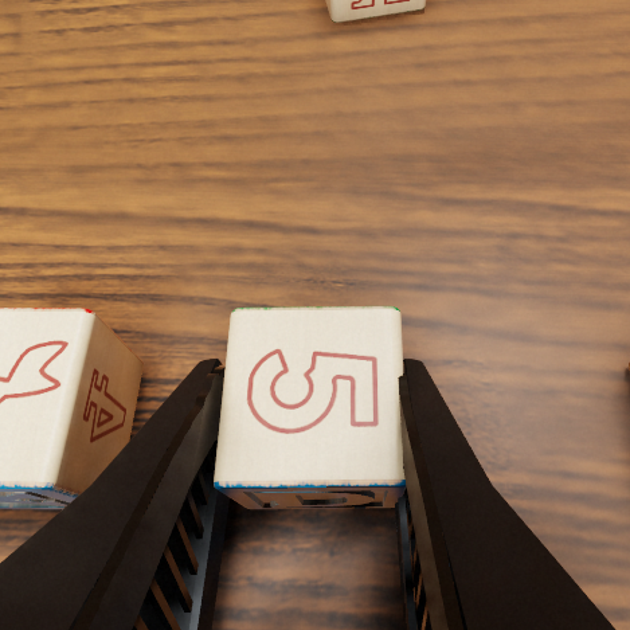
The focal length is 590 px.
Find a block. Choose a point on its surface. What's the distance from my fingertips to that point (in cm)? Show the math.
Where the fingertips would meet: pixel (319, 384), depth ≈ 11.0 cm
Block: pixel (281, 375), depth ≈ 9.6 cm
Ahead = object depth - fingertip depth = 9.6 - 11.0 = -1.4 cm
Right of the fingertips ≈ -0.5 cm
Down from the fingertips ≈ -0.4 cm
Straight-line distance = √(ahead² + right² + down²) = √((-1.4)² + (-0.5)² + (-0.4)²) = 1.5 cm
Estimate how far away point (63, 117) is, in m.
0.16
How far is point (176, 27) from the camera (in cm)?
18.0
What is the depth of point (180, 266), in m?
0.14
